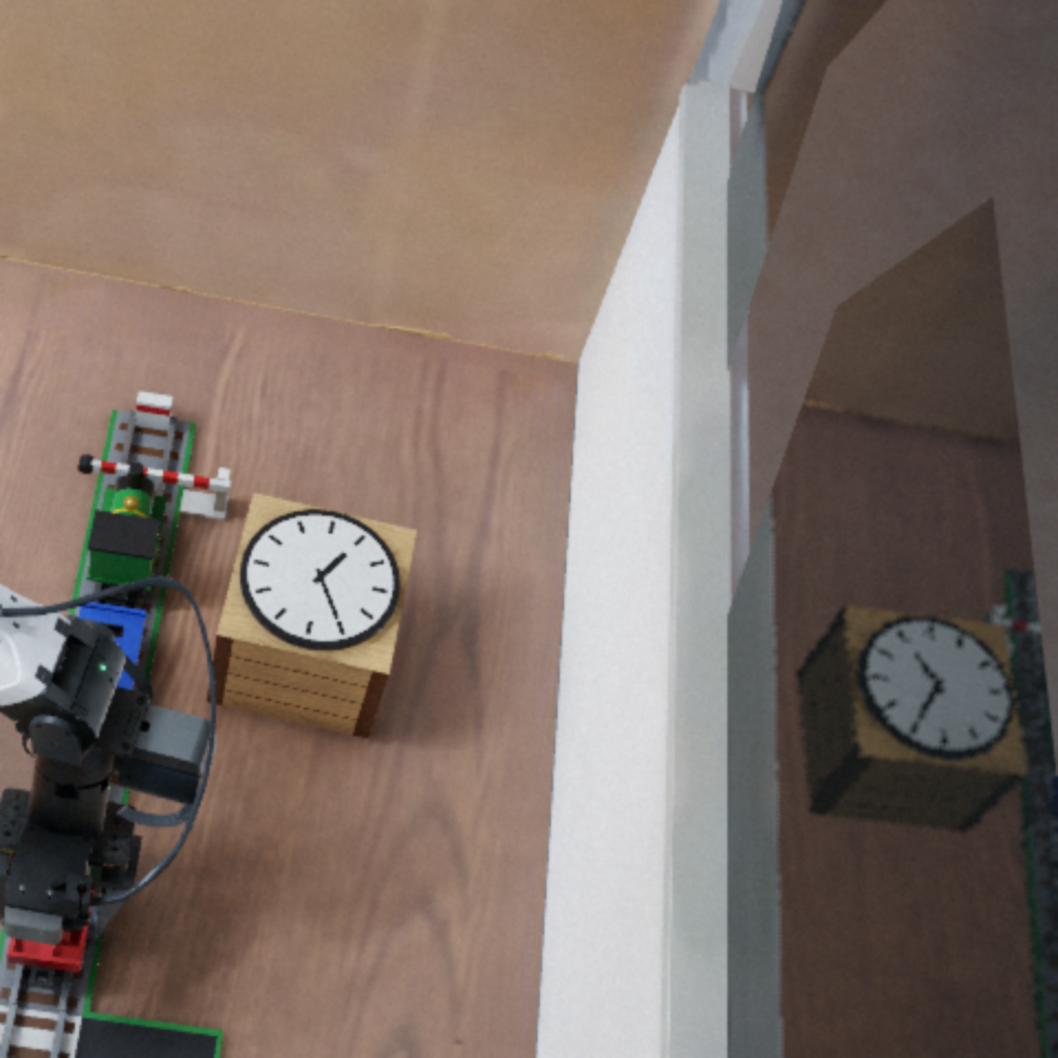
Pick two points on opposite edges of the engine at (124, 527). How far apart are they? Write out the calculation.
Physical span ~ 5.9 cm
Edges: (92, 521), (160, 534)
Span in pixels = sqrt((160 - 92)**2 + (534 - 521)**2) = 69 px
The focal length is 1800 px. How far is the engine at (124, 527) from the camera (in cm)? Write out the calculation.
Depth = focal length * physical span / span in pixels = 1800 * 5.9 / 69 = 153.9 cm
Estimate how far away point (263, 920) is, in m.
1.47
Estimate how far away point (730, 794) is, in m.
1.14
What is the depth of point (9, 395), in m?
1.71
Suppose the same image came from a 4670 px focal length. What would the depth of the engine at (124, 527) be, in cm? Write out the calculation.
Depth = focal length * physical span / span in pixels = 4670 * 5.9 / 69 = 399.3 cm
